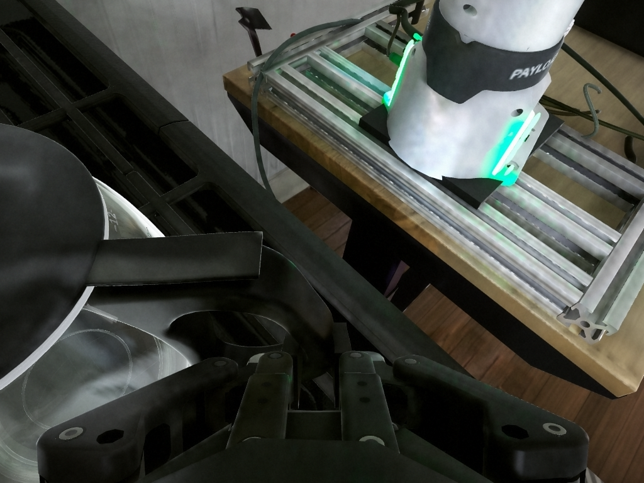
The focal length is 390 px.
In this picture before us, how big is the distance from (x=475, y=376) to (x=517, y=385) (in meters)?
0.132

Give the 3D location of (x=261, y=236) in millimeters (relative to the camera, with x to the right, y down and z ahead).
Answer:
(-19, -1, 122)

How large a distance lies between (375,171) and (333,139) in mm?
69

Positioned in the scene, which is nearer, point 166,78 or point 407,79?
point 407,79

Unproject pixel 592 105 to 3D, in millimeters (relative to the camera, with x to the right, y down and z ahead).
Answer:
(322, -162, 470)

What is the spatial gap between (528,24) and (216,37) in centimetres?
74.4

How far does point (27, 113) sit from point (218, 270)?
469 mm

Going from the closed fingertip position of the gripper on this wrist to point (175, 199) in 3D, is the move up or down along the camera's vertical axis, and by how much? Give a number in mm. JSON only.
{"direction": "up", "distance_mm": 83}

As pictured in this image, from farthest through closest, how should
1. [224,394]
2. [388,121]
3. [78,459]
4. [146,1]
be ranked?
[146,1] → [388,121] → [224,394] → [78,459]

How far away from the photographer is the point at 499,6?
0.978 feet

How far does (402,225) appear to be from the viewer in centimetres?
46.4

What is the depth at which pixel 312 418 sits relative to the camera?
4.17 inches

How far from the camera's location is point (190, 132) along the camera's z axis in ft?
1.200

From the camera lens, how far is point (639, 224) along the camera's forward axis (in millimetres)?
422

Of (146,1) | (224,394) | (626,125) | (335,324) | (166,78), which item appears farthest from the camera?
(166,78)

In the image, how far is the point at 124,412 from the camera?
0.338 feet

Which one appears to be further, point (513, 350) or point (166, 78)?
point (166, 78)

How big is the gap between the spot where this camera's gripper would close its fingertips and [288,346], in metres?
0.032

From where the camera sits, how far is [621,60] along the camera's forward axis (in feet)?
2.255

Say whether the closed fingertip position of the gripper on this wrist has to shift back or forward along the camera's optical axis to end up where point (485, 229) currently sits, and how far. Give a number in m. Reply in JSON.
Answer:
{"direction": "forward", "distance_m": 0.213}

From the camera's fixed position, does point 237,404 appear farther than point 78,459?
Yes

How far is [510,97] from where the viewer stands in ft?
1.173

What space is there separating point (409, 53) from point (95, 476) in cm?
43.9

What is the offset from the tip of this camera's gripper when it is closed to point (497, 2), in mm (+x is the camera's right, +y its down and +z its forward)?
(134, -229, 111)

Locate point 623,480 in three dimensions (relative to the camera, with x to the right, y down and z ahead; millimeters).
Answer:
(840, 666, 1098)

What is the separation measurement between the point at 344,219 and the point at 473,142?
112.4 cm

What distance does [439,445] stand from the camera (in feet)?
0.407
